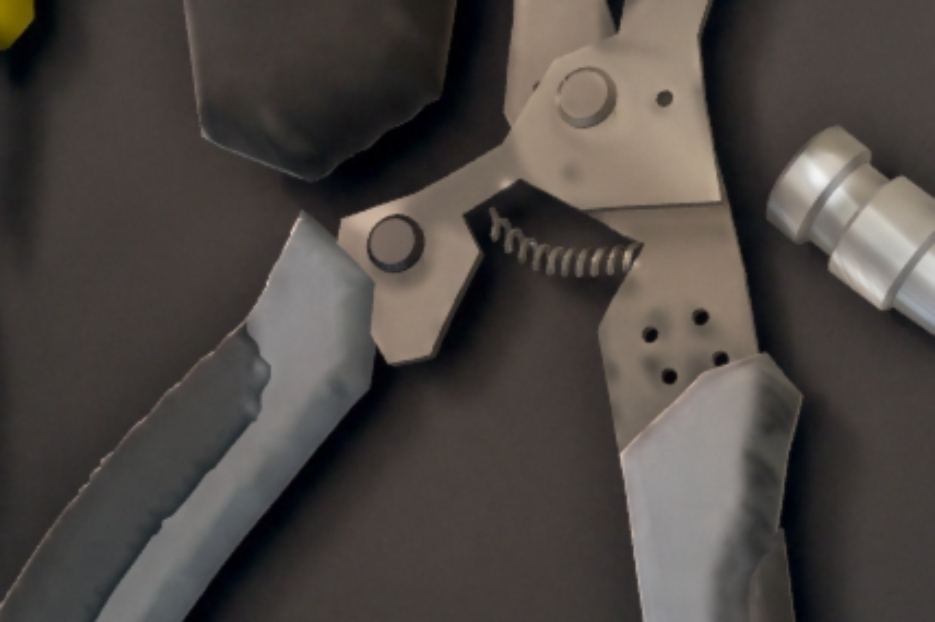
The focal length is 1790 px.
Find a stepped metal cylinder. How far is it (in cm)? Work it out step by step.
Location: (905, 265)
Endpoints: (855, 290), (927, 194)
Size in the image = sqrt((927 - 855)**2 + (290 - 194)**2) = 120 px
Actual size ~ 1.6 cm
Depth = focal length * actual size / size in the image = 1790 * 1.6 / 120 = 23.9 cm
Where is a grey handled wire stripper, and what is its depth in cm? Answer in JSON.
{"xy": [263, 404], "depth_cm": 26.6}
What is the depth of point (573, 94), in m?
0.264
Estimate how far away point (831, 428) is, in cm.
25.5
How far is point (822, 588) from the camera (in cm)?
25.0
